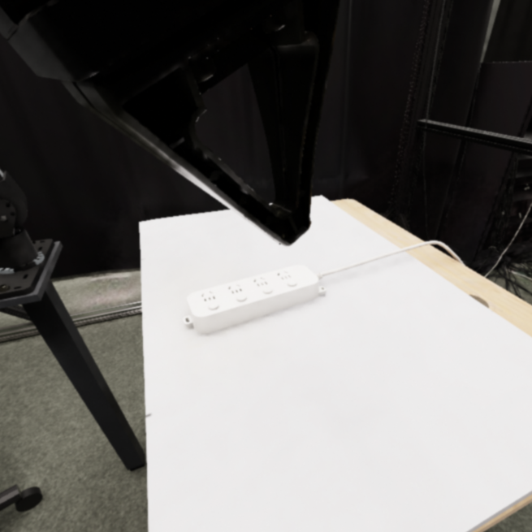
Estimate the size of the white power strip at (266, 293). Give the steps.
Physical size: about 21.3 cm
Opposite edges: (184, 317), (319, 279)
Apparent size = sqrt((319 - 184)^2 + (317 - 279)^2) = 140 px
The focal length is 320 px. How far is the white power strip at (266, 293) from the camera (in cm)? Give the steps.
Depth = focal length * physical size / apparent size = 320 * 21.3 / 140 = 48.7 cm
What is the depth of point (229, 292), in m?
0.481
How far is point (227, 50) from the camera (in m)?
0.077
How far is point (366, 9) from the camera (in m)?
1.480
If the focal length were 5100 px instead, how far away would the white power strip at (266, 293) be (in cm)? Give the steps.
Depth = focal length * physical size / apparent size = 5100 * 21.3 / 140 = 775.9 cm
